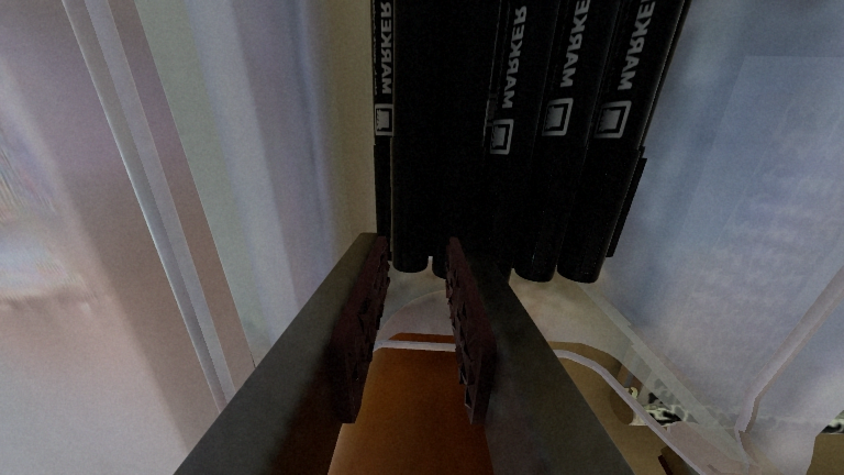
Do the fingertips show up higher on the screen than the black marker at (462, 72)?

Nope

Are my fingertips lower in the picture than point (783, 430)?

Nope

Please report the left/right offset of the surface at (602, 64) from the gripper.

5.1 centimeters right

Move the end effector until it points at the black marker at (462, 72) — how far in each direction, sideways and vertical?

1.2 centimeters right and 5.1 centimeters up

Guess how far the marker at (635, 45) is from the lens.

6.7 centimeters

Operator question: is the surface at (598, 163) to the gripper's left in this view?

Nope

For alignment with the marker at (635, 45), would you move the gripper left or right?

Right

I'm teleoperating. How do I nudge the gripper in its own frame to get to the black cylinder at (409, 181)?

0.3 centimeters left, 2.1 centimeters up and 1.5 centimeters forward

